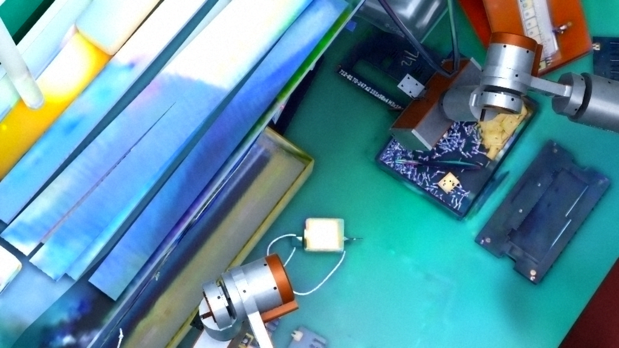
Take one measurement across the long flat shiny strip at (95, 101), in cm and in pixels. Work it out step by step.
True size ≈ 4.8 cm
Edges: (82, 90), (107, 112)
Apparent size = √((107 − 82)² + (112 − 90)²) = 33 px
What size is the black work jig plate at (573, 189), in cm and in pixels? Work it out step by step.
True size ≈ 19.1 cm
Edges: (509, 257), (575, 165)
Apparent size = √((575 − 509)² + (257 − 165)²) = 113 px
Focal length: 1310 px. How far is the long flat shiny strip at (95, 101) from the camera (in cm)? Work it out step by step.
Distance = focal length × true size / apparent size = 1310 × 4.8 / 33 = 190.5 cm
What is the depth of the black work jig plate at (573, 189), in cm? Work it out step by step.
Distance = focal length × true size / apparent size = 1310 × 19.1 / 113 = 221.4 cm
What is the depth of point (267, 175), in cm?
207.9
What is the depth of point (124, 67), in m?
1.842
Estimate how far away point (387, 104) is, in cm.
212.5
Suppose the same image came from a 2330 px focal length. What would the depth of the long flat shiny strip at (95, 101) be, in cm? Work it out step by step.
Distance = focal length × true size / apparent size = 2330 × 4.8 / 33 = 338.9 cm
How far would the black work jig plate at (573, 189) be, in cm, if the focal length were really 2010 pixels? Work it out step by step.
Distance = focal length × true size / apparent size = 2010 × 19.1 / 113 = 339.7 cm
